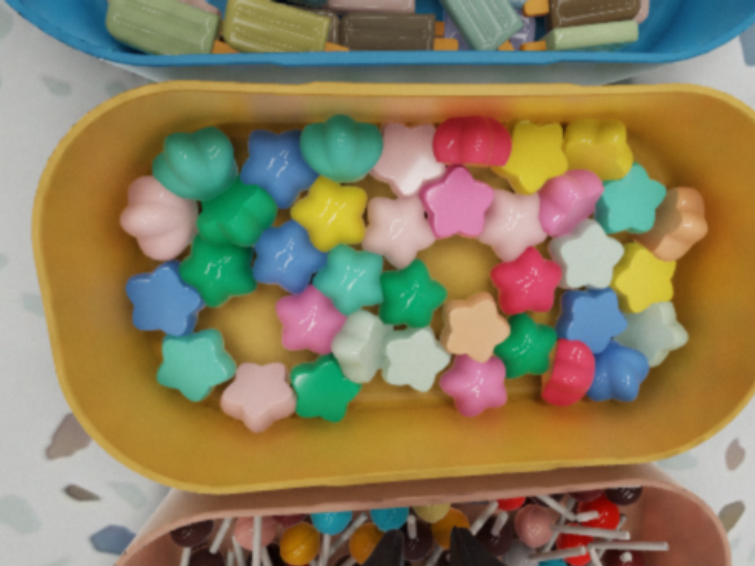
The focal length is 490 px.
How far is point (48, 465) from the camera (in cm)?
16.8
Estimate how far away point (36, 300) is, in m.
0.15
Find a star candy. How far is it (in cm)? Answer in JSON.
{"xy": [294, 269], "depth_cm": 14.5}
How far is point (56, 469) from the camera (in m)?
0.17
